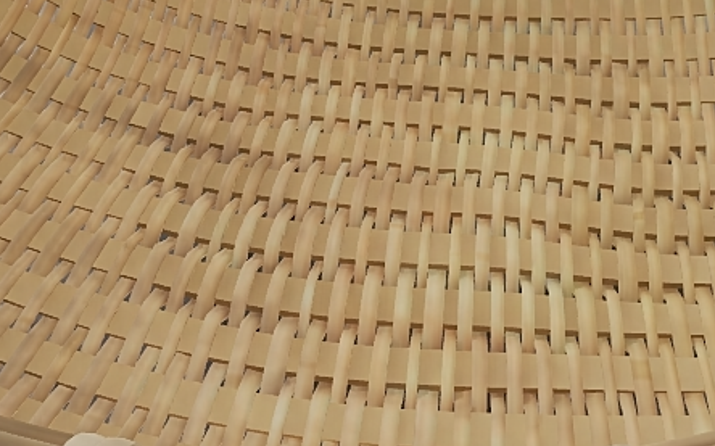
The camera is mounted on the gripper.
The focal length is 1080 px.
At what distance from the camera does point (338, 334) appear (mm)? 220 millimeters.
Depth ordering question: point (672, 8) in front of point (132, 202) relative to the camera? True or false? False.
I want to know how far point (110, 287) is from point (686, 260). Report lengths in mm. 122 millimeters.
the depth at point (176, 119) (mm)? 263 millimeters.
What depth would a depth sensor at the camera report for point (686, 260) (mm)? 232 millimeters.
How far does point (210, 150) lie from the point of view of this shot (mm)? 259 millimeters.
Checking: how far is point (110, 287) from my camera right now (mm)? 220 millimeters.
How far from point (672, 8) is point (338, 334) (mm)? 140 millimeters.
